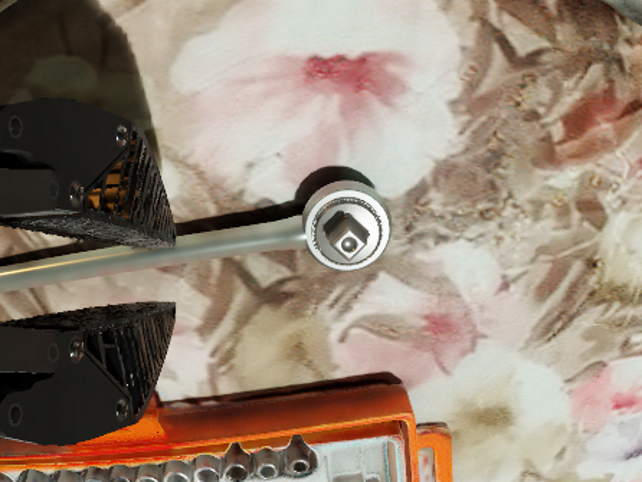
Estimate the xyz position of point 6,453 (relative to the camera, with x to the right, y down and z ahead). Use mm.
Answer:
(-135, 87, 248)

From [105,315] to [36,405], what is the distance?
0.139 ft

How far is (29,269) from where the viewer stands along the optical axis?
0.777ft

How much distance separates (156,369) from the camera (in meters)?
0.171

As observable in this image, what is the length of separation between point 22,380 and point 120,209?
50 millimetres

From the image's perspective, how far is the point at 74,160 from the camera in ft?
0.429

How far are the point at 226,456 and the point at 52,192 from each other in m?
0.164

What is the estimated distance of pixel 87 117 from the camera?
0.135 m

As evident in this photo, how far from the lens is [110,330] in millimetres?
144

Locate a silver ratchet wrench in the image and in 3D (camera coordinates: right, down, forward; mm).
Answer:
[330, 219], at (3, -7, 226)

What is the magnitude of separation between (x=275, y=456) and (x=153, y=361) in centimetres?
10.4

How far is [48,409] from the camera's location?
0.118 metres

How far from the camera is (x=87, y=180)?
0.136 metres

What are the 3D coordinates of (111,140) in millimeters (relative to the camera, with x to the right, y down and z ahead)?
(-48, -24, 146)

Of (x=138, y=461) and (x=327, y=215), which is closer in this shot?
(x=327, y=215)

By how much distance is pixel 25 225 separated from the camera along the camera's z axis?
0.144 m
